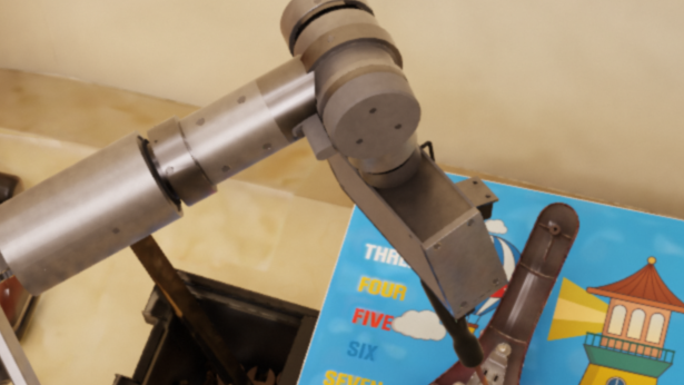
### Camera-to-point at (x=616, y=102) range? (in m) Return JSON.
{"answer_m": 2.04}

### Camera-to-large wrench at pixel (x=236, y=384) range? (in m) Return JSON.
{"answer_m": 2.15}

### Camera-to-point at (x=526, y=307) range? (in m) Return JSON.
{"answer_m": 1.89}

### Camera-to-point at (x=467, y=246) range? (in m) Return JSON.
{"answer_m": 1.61}

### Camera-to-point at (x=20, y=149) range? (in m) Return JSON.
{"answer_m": 2.37}

